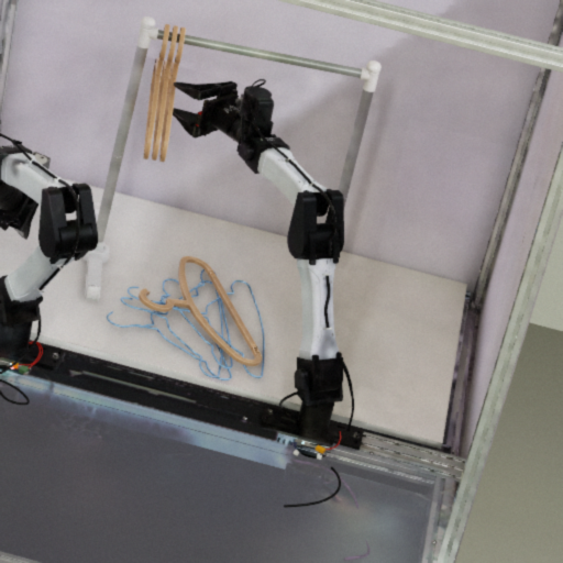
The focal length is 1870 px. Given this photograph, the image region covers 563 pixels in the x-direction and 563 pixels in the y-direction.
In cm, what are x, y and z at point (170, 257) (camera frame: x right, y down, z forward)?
(-24.6, -5.3, 416.9)

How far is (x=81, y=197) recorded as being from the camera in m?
3.439

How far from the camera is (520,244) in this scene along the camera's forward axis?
12.116ft

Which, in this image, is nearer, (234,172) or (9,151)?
(9,151)

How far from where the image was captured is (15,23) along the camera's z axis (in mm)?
4237

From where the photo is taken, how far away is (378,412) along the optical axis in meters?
3.783

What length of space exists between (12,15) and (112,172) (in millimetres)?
487

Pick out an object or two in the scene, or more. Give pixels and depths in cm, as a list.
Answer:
- beige hanger (254,348): 387.2 cm
- clothes rack (94,260): 404.5 cm

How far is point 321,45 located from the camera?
4.148 metres

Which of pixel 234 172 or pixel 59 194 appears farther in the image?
pixel 234 172

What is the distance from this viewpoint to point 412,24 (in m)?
2.934

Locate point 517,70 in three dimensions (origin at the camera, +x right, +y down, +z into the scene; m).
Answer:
(0.517, -0.461, 4.102)

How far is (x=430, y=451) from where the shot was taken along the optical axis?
3.690 metres

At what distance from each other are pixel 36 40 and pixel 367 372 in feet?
3.594

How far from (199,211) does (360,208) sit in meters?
0.379

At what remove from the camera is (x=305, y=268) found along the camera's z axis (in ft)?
11.770

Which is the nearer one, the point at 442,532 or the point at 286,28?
the point at 442,532

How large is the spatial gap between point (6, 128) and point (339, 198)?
1.102m
